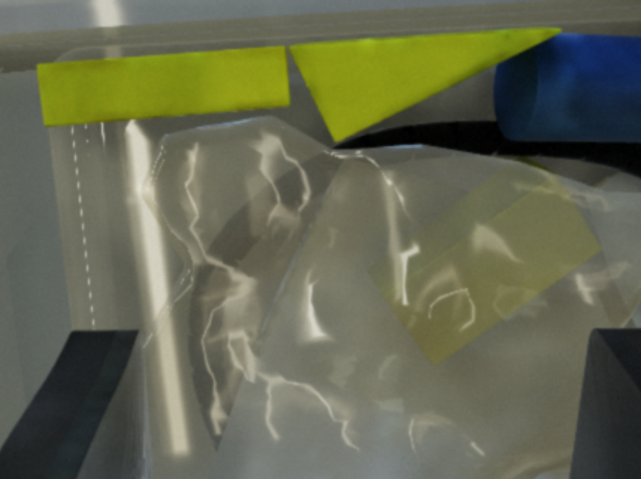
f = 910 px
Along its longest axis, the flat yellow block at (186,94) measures 58mm.
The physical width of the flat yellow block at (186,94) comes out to 14mm.
